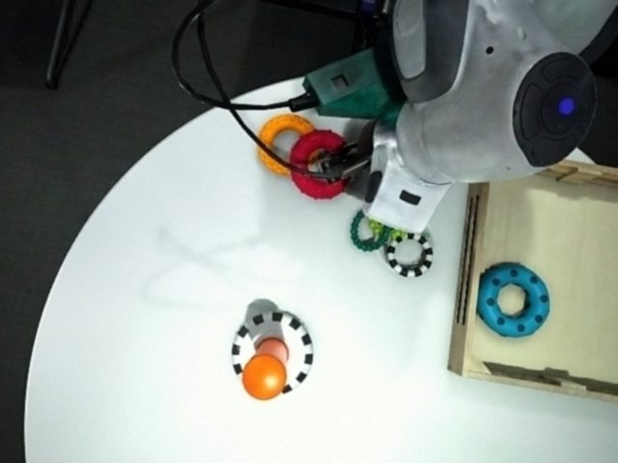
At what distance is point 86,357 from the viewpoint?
0.589 m

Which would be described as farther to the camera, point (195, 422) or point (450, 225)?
point (450, 225)

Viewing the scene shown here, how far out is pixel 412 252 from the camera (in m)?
0.623

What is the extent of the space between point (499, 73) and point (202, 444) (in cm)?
54.2

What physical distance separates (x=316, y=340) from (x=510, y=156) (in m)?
0.383

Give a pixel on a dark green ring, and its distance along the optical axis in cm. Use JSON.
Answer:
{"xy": [354, 233], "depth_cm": 61.1}

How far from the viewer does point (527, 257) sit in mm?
624

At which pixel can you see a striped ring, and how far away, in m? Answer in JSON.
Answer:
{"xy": [393, 265], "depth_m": 0.586}

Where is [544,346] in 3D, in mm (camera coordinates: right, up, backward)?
(319, -156, -608)

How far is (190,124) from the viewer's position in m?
0.638

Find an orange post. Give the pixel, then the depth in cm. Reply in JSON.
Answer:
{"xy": [266, 337], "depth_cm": 57.6}

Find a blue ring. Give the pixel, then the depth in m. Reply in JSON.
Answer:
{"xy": [487, 297], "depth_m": 0.587}

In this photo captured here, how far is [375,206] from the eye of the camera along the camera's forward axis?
41.8 centimetres

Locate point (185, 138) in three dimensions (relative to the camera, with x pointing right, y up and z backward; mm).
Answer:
(-175, 132, -635)

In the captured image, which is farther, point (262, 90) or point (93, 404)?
point (262, 90)

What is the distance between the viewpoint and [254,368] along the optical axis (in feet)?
1.336

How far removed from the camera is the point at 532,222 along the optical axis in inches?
24.86

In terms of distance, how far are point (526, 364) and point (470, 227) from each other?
0.199 meters

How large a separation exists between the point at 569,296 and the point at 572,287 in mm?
13

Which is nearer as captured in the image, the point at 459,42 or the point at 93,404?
the point at 459,42

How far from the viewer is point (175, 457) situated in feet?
1.889
